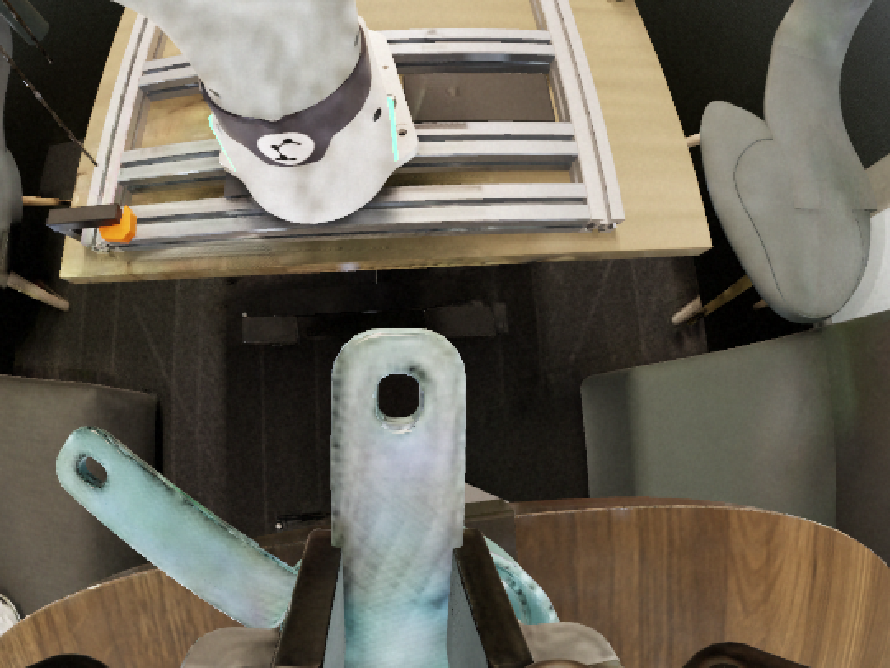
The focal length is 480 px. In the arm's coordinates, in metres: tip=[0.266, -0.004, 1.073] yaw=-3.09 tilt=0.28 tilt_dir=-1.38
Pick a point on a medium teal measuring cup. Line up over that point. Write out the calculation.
Medium teal measuring cup: at (187, 548)
Spot straight below the gripper: (402, 410)
Error right in the image ≈ -0.054 m
Error up in the image ≈ -0.008 m
Image right, in the arm's axes = (cos(yaw), sin(yaw)) = (cos(-3.09), sin(-3.09)) = (-0.999, -0.052)
Image up, in the arm's axes = (-sin(yaw), cos(yaw)) = (0.052, -0.999)
Move = error right × image right + error up × image up = -0.054 × (-0.999, -0.052) + (-0.008) × (0.052, -0.999) = (0.054, 0.011) m
New position = tip + move = (0.266, -0.004) + (0.054, 0.011) = (0.320, 0.007) m
Length of the move = √(0.054² + 0.011²) = 0.055 m
Lined up to begin with (within 0.02 m)? 0.055 ≥ 0.02, so no
